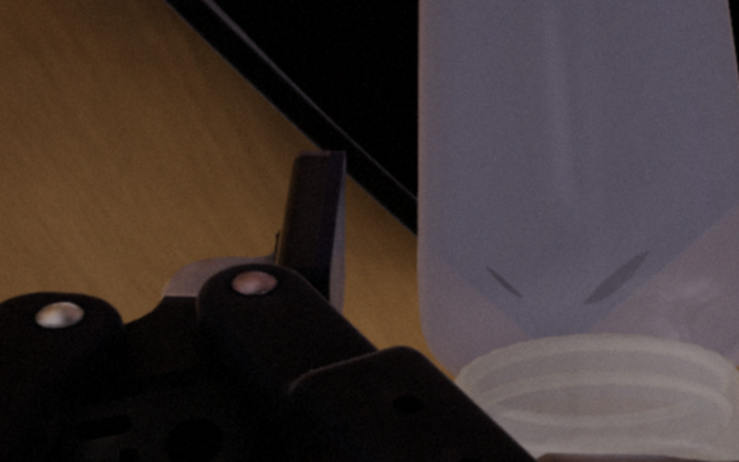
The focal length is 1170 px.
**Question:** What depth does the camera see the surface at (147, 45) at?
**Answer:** 265 millimetres.

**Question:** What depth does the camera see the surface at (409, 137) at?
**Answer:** 263 millimetres.

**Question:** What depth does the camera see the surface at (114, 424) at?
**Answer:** 115 millimetres.

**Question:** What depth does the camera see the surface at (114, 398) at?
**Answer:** 113 millimetres.

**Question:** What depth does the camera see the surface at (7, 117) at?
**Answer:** 266 millimetres.

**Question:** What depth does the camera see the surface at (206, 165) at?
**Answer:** 267 millimetres.

